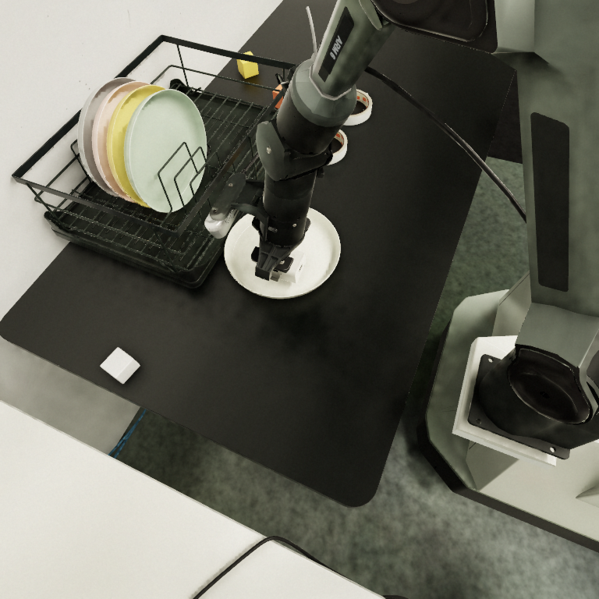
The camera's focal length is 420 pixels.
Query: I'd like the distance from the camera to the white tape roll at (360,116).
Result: 81.6 cm
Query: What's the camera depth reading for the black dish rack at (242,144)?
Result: 62.8 cm
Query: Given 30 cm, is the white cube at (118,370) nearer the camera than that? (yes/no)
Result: No
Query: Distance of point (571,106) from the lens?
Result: 19.7 cm
